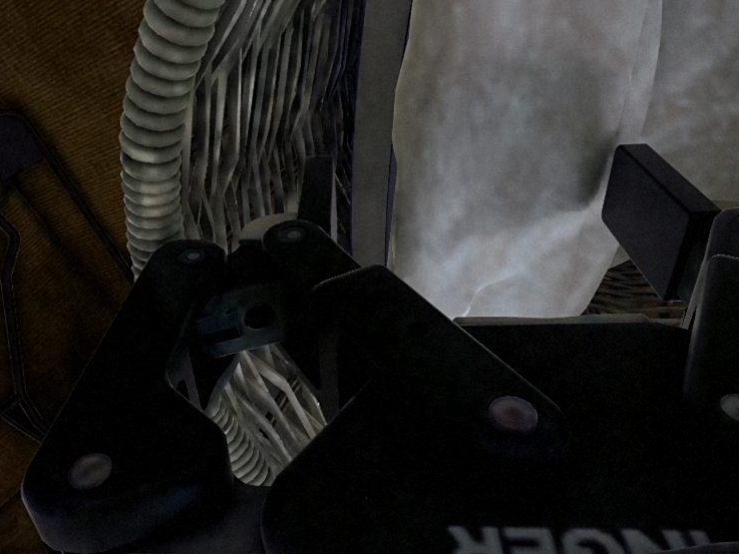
(1) What depth would a depth sensor at the camera report for the point at <641, 245>?
Solution: approx. 0.144 meters
(2) How long would a straight line from the point at <29, 480> to the clothes hanger at <14, 143> be?
Solution: approx. 0.422 meters
(3) Which is further off, the point at <279, 395> or the clothes hanger at <14, 143>?
Solution: the clothes hanger at <14, 143>
(4) I need the actual distance from the point at <99, 333> to the point at <685, 159>, not the on-screen one.
Solution: approx. 0.445 meters
(5) Along the viewing direction, how far away is the point at <311, 427>?
Solution: approx. 0.185 meters
(6) Depth reading at the point at <685, 159>?
Solution: approx. 0.225 meters
